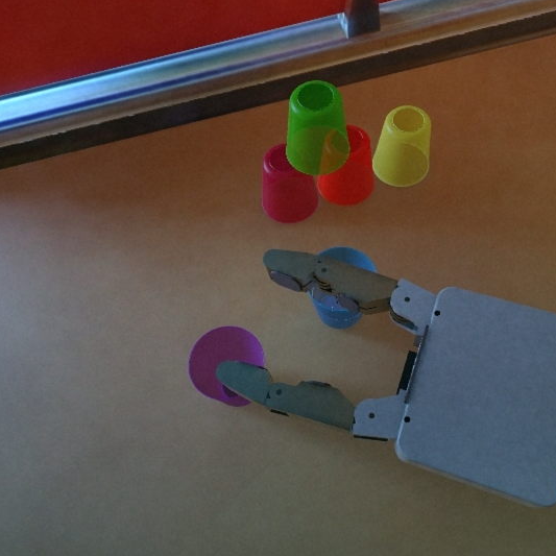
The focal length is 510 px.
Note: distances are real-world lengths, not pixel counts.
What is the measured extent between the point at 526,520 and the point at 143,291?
50.8 cm

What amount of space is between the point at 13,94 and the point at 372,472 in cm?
72.5

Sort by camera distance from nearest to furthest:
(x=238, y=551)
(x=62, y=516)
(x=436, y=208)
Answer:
(x=238, y=551)
(x=62, y=516)
(x=436, y=208)

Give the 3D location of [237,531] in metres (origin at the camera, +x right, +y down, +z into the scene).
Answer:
(-0.042, 0.264, 0.520)

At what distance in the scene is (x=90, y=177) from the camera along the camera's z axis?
0.754 meters

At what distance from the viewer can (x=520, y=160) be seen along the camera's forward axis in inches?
27.39

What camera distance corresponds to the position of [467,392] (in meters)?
0.403

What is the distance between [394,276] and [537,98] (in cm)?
36.7

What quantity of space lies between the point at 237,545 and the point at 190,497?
7.0 cm

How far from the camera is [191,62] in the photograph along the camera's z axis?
768mm

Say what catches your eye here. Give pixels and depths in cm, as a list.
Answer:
- green plastic cup (321, 154): 58.5 cm
- yellow plastic cup (405, 128): 63.2 cm
- pink plastic cup (279, 197): 64.7 cm

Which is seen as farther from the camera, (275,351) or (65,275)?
(65,275)

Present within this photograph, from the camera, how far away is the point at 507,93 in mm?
752

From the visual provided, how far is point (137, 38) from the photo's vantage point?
708 mm

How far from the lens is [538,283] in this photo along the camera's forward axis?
611 millimetres

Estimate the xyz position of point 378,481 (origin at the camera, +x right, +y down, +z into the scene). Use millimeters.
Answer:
(106, 216, 527)

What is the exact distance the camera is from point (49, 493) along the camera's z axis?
0.556 m

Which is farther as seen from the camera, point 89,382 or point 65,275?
point 65,275
